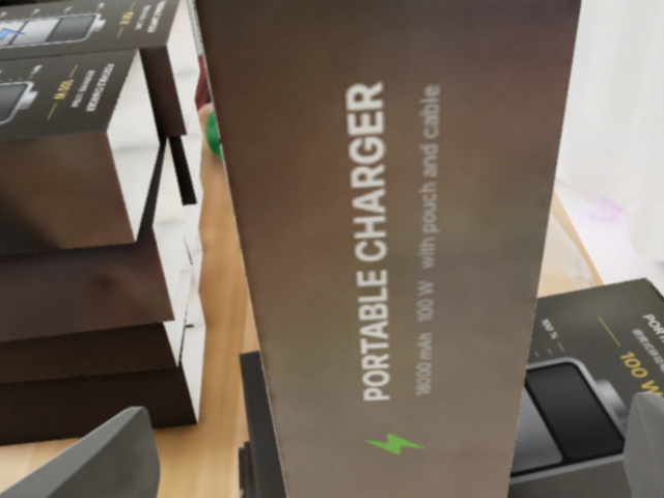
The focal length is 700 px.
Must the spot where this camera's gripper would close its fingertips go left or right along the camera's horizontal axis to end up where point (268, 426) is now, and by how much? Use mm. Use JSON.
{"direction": "left", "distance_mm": 32}

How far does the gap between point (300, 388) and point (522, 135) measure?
80 mm

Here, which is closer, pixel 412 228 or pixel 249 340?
pixel 412 228

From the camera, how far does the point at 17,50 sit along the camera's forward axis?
0.411m

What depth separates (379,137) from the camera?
4.97 inches

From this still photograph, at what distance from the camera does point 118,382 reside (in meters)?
0.465

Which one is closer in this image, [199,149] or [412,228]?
[412,228]

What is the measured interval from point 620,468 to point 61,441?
0.388m

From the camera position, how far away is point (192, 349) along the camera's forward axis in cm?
55.2

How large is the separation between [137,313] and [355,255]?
27.8 cm

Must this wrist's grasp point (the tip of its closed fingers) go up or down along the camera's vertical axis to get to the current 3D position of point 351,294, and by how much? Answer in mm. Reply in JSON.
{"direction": "up", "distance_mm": 19}

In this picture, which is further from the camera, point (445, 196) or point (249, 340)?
point (249, 340)

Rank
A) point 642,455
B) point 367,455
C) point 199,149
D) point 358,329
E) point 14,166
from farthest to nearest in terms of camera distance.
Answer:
1. point 199,149
2. point 14,166
3. point 367,455
4. point 358,329
5. point 642,455

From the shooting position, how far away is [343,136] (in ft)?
0.413

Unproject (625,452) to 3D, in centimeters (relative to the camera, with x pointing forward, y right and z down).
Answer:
(11.1, 4.6, 3.2)

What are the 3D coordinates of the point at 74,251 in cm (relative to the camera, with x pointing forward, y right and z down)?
(37.0, -13.6, 0.1)

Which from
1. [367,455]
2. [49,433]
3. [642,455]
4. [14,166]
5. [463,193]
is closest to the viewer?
[642,455]

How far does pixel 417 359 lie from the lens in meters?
0.162

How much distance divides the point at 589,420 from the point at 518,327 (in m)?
0.116

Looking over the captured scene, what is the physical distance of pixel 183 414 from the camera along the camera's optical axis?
486 millimetres

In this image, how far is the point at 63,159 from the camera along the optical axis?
32.9 centimetres

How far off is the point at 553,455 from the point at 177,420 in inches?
12.31

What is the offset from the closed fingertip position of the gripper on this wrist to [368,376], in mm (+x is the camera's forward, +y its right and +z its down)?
(53, 0, 1)

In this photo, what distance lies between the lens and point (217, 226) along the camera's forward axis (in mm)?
681

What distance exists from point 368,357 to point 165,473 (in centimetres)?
34.8

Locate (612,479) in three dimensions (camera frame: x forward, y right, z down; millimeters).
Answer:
(232, 93, 76)

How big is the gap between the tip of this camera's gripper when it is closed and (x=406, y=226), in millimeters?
43
